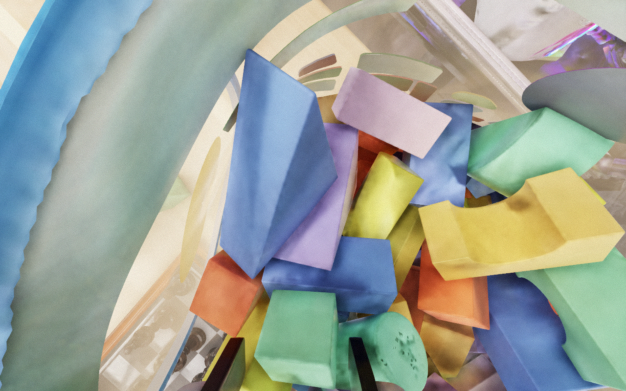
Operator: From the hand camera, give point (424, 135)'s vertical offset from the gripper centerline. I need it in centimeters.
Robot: up: 11.9
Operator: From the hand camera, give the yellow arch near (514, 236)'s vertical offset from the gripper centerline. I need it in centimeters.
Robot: up: 6.0
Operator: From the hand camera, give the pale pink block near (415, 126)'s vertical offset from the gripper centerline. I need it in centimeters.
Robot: up: 12.3
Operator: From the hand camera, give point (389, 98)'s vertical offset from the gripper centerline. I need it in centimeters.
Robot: up: 13.7
